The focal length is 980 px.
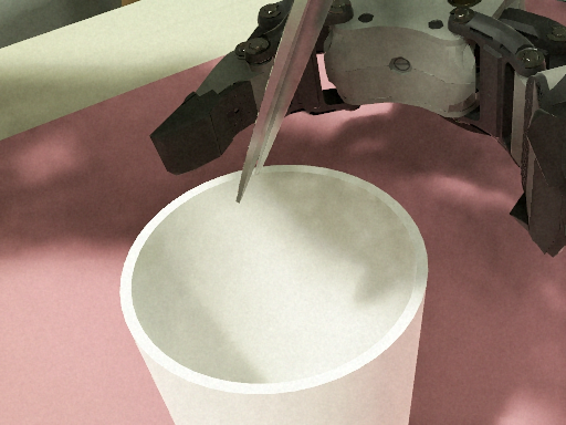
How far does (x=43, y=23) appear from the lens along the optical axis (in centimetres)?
71.0

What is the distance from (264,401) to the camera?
0.774 feet

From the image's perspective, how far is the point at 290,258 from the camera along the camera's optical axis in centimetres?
31.2

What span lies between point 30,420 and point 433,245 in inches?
7.02

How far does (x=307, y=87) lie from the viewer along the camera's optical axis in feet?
1.22

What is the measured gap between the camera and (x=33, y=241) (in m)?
0.44

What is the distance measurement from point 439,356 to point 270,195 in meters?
0.12

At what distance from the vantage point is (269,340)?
13.14 inches

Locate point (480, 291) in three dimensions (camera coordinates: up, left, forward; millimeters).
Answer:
(-32, -80, 393)

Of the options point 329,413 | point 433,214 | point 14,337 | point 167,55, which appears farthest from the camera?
point 167,55

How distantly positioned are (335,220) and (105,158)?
0.21 m

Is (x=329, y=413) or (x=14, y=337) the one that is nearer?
(x=329, y=413)

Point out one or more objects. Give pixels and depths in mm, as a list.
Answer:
- gold handled scissors (304, 32): 178 mm

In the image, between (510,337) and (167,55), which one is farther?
(167,55)

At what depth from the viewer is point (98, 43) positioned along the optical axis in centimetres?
56.0

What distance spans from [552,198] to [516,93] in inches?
1.68

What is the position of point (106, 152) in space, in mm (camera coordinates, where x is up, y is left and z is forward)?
(30, 87, 483)

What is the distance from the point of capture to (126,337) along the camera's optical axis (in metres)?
0.40
